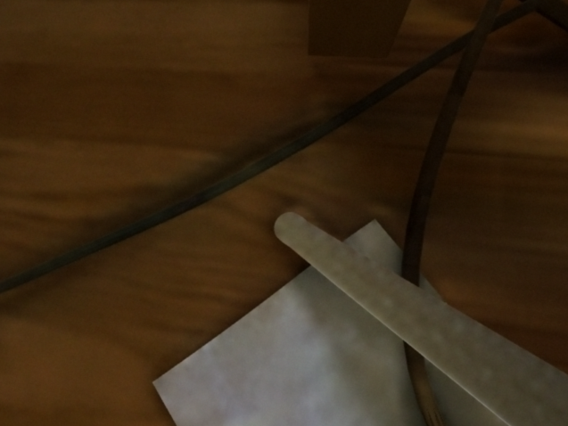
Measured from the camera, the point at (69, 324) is 17 centimeters away.
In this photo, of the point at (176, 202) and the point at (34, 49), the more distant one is the point at (34, 49).
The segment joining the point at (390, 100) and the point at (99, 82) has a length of 20 centimeters.
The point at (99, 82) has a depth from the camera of 21 centimeters.
